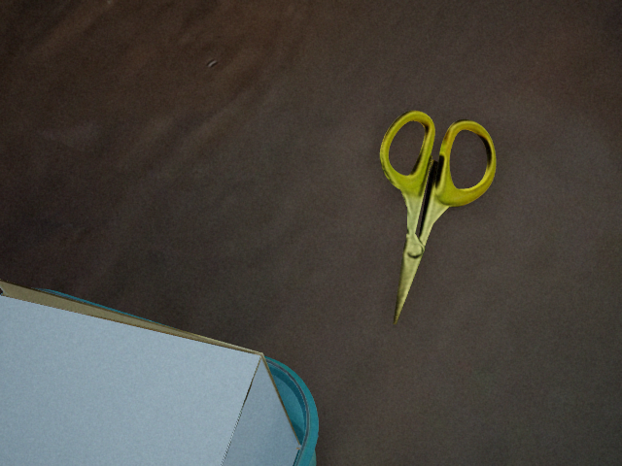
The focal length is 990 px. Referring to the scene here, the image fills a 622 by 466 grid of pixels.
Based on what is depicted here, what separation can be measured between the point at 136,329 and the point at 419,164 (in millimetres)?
176

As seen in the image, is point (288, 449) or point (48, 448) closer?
point (48, 448)

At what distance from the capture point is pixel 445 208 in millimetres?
431

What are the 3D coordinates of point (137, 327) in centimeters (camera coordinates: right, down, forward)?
(-5.4, 3.0, 31.0)

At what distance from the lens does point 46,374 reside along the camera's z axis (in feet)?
1.003

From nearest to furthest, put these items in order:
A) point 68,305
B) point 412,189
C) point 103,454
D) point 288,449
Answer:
point 103,454 → point 68,305 → point 288,449 → point 412,189

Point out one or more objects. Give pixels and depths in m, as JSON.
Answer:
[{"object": "yellow handled scissors", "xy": [412, 186], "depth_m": 0.435}]

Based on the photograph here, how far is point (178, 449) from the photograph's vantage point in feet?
0.956

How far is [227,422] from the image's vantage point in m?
0.294

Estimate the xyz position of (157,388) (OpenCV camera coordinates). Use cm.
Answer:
(-4.6, 4.7, 30.0)

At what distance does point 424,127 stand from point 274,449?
174 millimetres

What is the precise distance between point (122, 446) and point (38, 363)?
3.9 centimetres

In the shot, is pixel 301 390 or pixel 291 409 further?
pixel 291 409

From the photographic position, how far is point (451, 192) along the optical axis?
1.413 ft

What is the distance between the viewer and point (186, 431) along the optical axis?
294 mm

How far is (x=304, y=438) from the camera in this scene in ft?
1.070

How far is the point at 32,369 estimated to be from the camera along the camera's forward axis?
0.307m

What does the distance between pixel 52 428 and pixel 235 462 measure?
0.183 ft
